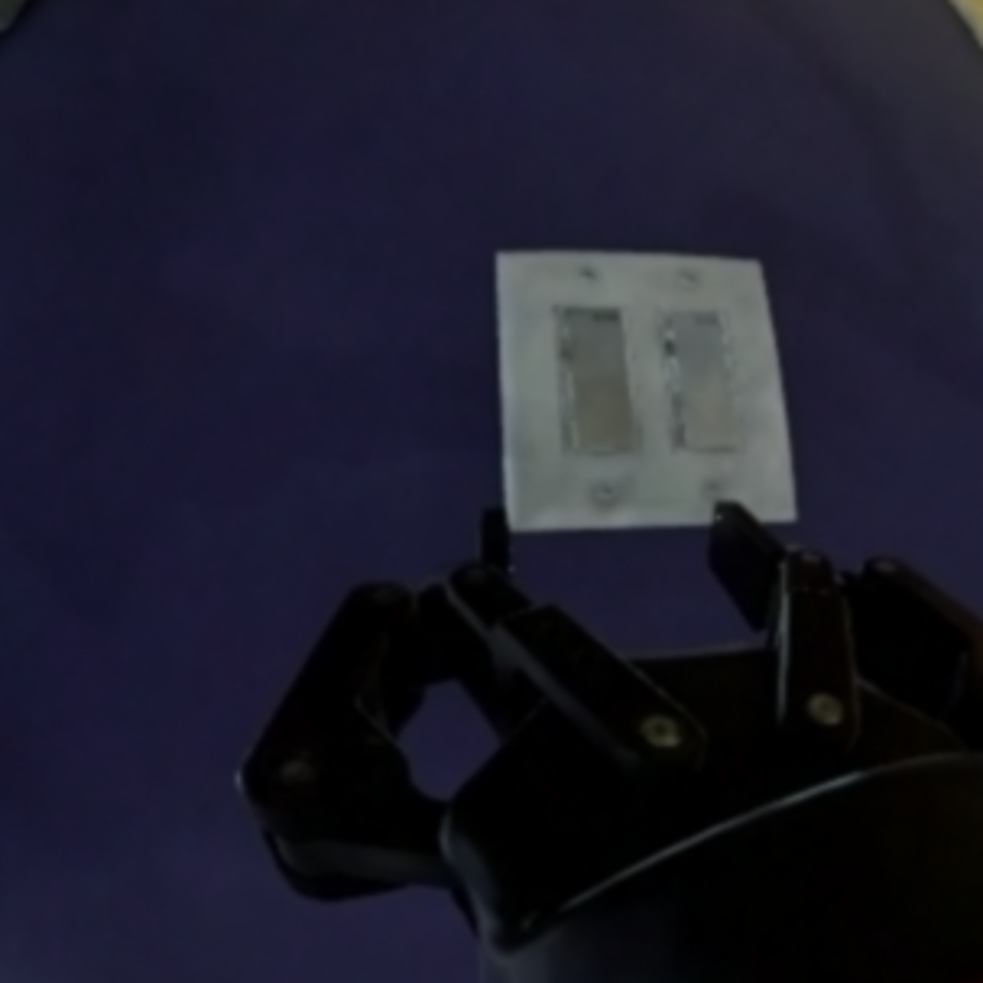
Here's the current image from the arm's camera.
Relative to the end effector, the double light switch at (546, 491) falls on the left.
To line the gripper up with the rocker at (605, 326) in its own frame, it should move 1.5 cm to the right and 5.0 cm up.
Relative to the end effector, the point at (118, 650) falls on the left.
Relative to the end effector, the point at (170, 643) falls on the left.
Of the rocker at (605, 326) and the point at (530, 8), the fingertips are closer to the rocker at (605, 326).
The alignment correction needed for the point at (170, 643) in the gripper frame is 17.6 cm to the left and 6.9 cm down.
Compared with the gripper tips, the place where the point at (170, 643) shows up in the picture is lower.
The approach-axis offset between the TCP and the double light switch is 6.4 cm.
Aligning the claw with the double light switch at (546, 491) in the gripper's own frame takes 1.2 cm to the left and 1.3 cm down.
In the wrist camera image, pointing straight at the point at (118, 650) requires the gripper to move down.
